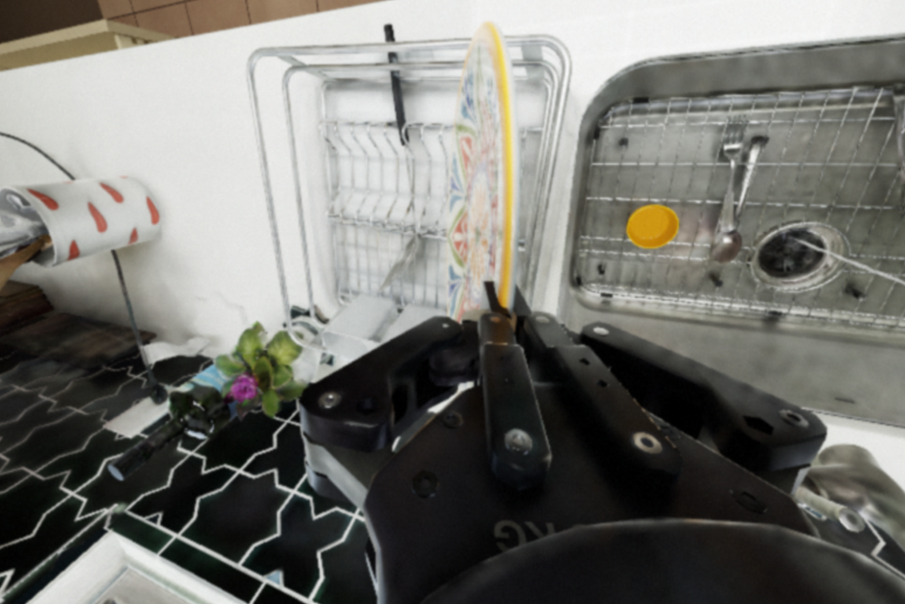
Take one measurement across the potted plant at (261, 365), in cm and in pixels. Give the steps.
Physical size: about 12.6 cm
Edges: (238, 340), (292, 399)
Size in pixels = sqrt((292 - 238)^2 + (399 - 340)^2) = 80 px
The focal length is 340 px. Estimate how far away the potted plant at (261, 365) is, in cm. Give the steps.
Depth = focal length * physical size / size in pixels = 340 * 12.6 / 80 = 53.5 cm
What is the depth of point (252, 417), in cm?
64.0
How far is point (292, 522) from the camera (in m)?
0.462
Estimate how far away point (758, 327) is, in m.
0.592
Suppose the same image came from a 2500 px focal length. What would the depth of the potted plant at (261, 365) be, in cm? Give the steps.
Depth = focal length * physical size / size in pixels = 2500 * 12.6 / 80 = 393.8 cm
